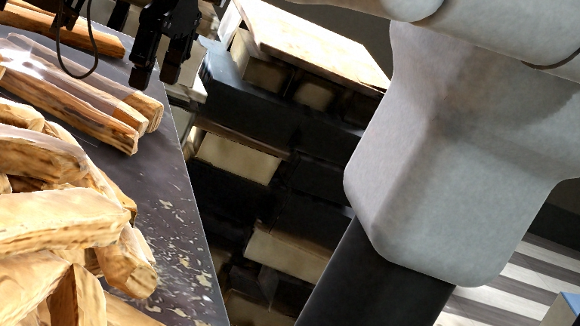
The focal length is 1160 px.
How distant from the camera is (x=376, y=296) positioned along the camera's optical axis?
3.861 ft

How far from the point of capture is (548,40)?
31.23 inches

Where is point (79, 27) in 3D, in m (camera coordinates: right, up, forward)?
(-0.254, 0.163, 1.397)

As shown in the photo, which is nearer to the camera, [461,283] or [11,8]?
[461,283]

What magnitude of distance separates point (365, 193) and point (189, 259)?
0.24 meters

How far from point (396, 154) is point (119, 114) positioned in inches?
11.14

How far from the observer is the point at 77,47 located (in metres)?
1.39

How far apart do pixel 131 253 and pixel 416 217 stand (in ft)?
1.32

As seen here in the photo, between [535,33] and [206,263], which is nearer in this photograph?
[535,33]

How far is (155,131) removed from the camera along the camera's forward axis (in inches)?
49.27

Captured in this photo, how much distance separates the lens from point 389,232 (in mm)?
1120

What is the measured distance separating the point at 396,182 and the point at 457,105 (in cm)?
11.6

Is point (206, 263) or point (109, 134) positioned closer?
point (206, 263)

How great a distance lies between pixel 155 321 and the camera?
2.615 feet

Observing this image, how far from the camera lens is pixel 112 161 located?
112.2 centimetres

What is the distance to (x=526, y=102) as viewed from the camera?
1031 mm

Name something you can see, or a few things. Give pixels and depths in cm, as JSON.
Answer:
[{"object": "brown stick", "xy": [22, 146], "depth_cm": 75.3}]

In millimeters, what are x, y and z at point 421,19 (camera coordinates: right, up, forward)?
(86, 94, 758)
